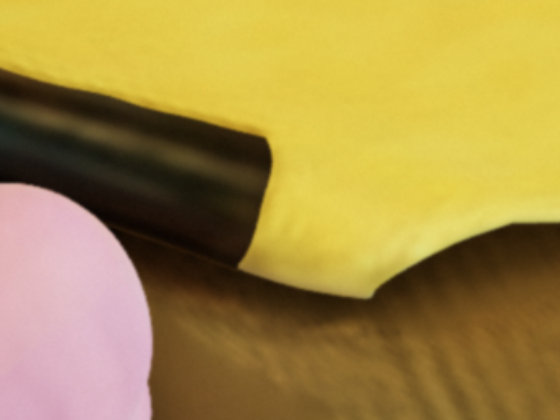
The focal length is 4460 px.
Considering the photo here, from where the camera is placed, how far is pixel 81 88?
59.5 centimetres

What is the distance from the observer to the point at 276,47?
2.025 feet

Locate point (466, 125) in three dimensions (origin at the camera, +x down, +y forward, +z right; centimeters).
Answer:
(-1.1, 60.5, 2.5)

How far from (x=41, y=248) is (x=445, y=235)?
6.4cm

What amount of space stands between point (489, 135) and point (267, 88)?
0.031 metres

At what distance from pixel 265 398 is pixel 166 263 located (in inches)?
1.08

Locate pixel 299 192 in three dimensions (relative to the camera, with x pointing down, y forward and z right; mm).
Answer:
(-2, 583, 3)

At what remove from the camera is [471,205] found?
581 mm

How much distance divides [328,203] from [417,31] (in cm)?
5.0

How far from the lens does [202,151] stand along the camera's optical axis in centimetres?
58.7

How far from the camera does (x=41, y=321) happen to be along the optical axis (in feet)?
1.760

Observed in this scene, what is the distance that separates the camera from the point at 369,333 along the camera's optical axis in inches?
23.00

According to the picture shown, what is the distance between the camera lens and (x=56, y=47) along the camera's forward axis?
60.5 cm

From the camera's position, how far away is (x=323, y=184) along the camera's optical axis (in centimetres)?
58.3

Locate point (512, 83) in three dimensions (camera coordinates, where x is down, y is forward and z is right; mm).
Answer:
(-17, 615, 32)

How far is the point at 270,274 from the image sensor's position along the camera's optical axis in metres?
0.584
